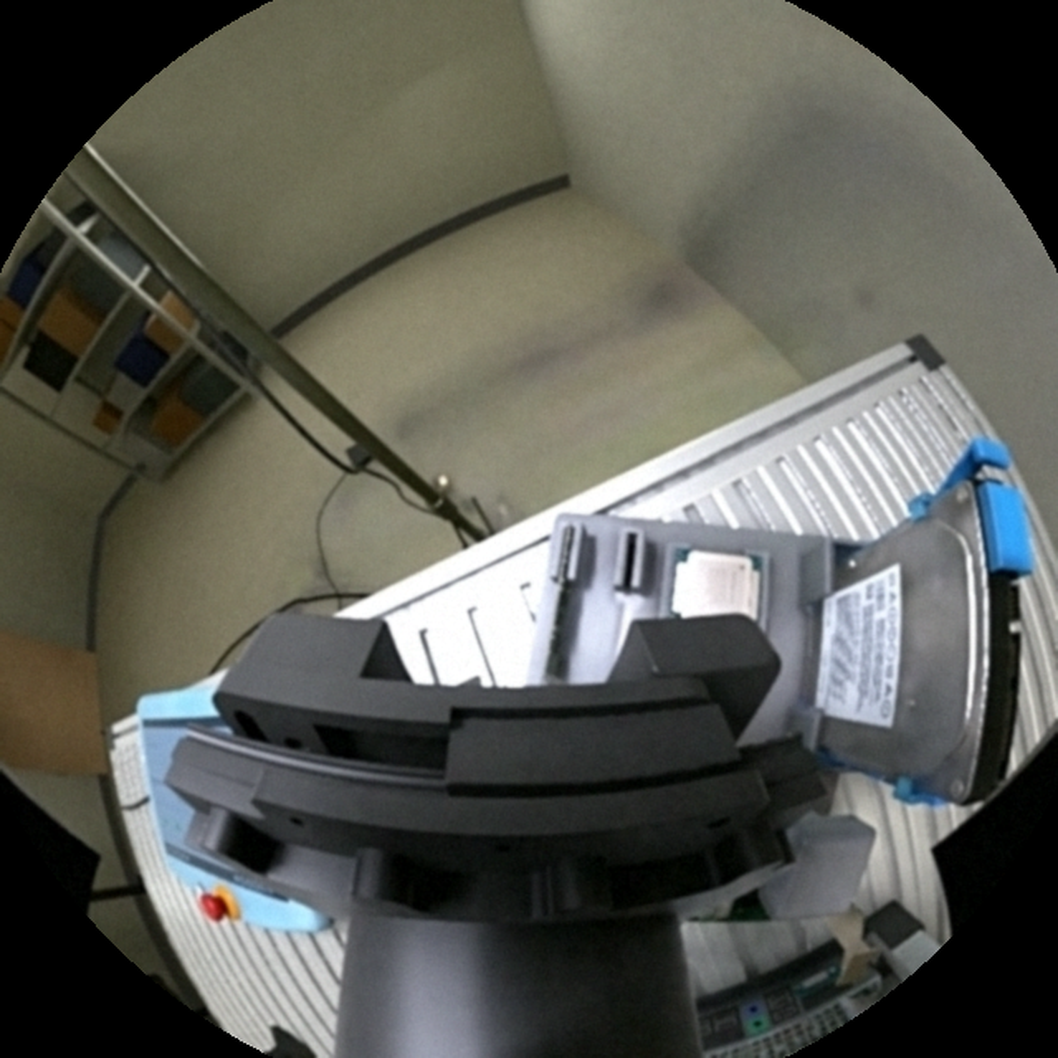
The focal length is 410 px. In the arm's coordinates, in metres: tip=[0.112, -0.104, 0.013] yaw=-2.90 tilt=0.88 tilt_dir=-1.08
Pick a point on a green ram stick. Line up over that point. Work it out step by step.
Green ram stick: at (548, 663)
Going straight down, the gripper lands at: (552, 677)
Offset right in the image ≈ 0.004 m
Offset up in the image ≈ 0.008 m
Image right, in the arm's axes = (cos(yaw), sin(yaw)) = (cos(-2.90), sin(-2.90)) = (-0.971, -0.239)
Image up, in the arm's axes = (-sin(yaw), cos(yaw)) = (0.239, -0.971)
Move = offset right × image right + offset up × image up = 0.004 × (-0.971, -0.239) + 0.008 × (0.239, -0.971) = (-0.002, -0.009) m
Goal = tip + move = (0.112, -0.104) + (-0.002, -0.009) = (0.110, -0.113) m
Length of the move = √((-0.002)² + (-0.009)²) = 0.009 m
Lined up already (within 0.02 m)? 0.009 < 0.02, so yes
